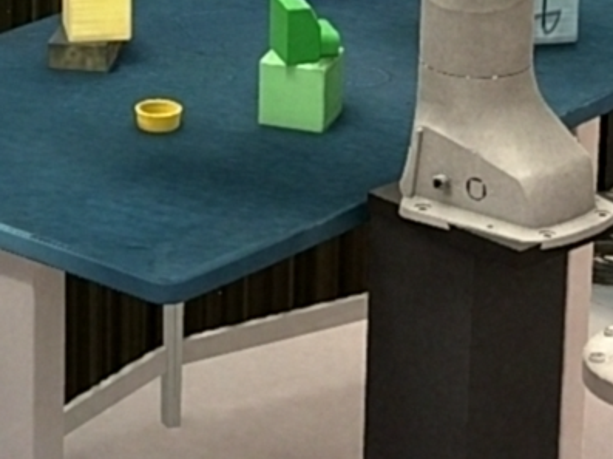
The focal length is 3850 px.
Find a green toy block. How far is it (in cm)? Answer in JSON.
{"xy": [301, 28], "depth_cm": 394.7}
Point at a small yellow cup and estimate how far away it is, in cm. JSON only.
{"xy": [152, 118], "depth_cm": 395.2}
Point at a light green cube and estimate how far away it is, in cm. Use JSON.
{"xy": [287, 105], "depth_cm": 397.4}
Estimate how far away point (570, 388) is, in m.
4.729
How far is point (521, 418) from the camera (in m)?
3.828
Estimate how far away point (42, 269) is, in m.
3.842
